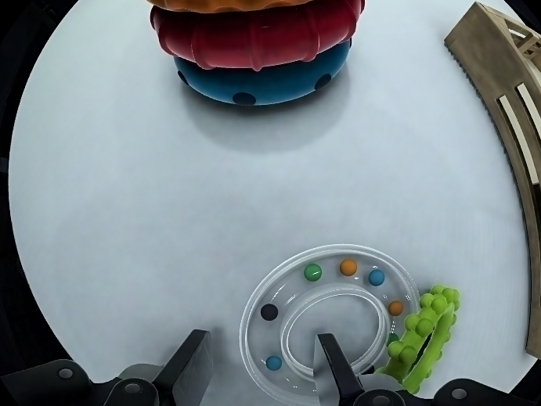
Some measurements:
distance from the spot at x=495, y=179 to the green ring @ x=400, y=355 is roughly 13.6 centimetres
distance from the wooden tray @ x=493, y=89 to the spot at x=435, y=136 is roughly 7.8 centimetres
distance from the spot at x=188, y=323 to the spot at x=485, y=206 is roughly 18.8 centimetres
